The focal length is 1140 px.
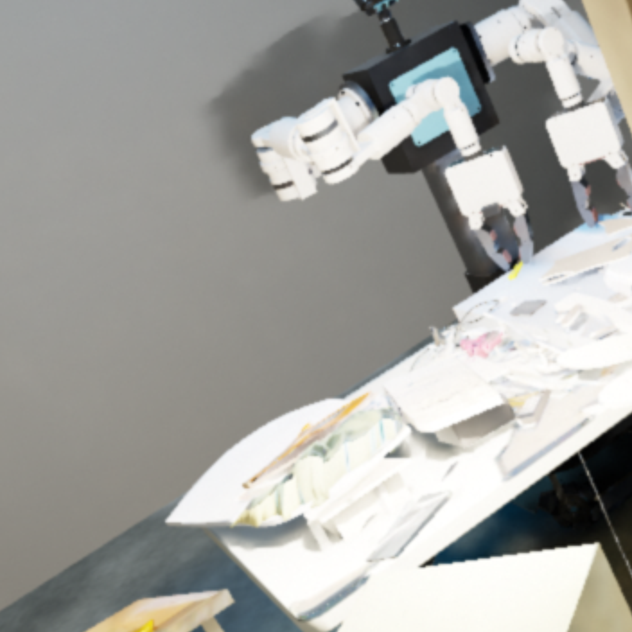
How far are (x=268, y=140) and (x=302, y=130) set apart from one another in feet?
0.980

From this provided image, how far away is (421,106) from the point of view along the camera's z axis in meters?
2.694

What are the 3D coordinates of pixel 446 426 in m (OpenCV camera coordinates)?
(0.235, 0.199, 2.050)

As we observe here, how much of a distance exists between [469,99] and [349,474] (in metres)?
1.271

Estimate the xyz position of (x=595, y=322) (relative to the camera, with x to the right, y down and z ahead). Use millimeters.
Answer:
(573, 11, 2313)

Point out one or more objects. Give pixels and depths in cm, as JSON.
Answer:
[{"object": "off-white foam slab", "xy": [438, 386], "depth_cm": 227.5}, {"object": "flat light grey strip", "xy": [401, 535], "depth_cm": 194.8}]

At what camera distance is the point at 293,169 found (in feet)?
9.341

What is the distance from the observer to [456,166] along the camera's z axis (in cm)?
272.5

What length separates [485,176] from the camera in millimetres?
2711

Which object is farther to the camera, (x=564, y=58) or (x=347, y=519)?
(x=564, y=58)

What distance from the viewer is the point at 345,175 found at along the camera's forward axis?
2.547 meters

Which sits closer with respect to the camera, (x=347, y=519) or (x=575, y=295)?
(x=347, y=519)

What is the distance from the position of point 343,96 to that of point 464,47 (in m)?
0.332

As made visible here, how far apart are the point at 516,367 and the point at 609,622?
101.3cm

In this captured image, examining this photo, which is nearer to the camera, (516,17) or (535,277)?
(535,277)

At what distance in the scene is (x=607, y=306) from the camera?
7.529 feet

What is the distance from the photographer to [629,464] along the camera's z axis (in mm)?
3115

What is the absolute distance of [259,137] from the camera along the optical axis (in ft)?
9.340
